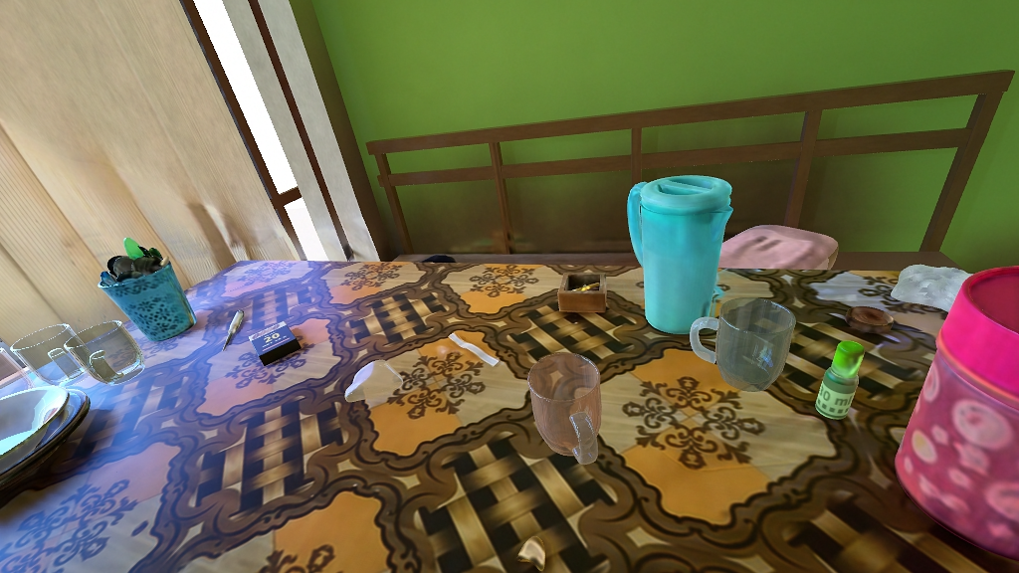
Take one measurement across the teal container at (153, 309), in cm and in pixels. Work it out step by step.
Actual span ≈ 13.6 cm
Opposite edges: (137, 279), (165, 340)
Span in the image = √((165 - 137)² + (340 - 279)²) = 67 px
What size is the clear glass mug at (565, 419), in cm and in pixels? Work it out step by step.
Actual span ≈ 10.9 cm
Opposite edges: (562, 353), (568, 455)
Span in the image = √((568 - 562)² + (455 - 353)²) = 102 px
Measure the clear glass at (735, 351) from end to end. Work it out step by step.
Actual span ≈ 10.8 cm
Opposite edges: (725, 381), (754, 297)
Span in the image = √((754 - 725)² + (381 - 297)²) = 89 px
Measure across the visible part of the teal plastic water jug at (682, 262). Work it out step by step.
Actual span ≈ 12.8 cm
Opposite edges: (634, 253), (717, 269)
Span in the image = √((717 - 634)² + (269 - 253)²) = 85 px
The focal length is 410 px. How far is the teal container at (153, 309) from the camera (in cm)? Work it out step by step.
Depth = focal length × actual span / span in the image = 410 × 13.6 / 67 = 83.2 cm
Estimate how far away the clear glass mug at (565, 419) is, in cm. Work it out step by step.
Depth = focal length × actual span / span in the image = 410 × 10.9 / 102 = 43.8 cm
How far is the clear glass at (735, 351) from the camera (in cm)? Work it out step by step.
Depth = focal length × actual span / span in the image = 410 × 10.8 / 89 = 49.8 cm
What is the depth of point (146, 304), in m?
0.769
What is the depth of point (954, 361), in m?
0.296
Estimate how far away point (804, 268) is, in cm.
113.5
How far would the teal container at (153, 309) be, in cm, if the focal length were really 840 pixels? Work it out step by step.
Depth = focal length × actual span / span in the image = 840 × 13.6 / 67 = 170.5 cm
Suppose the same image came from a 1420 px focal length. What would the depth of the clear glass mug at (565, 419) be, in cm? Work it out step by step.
Depth = focal length × actual span / span in the image = 1420 × 10.9 / 102 = 151.7 cm
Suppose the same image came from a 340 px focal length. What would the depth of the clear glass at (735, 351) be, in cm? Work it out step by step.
Depth = focal length × actual span / span in the image = 340 × 10.8 / 89 = 41.3 cm
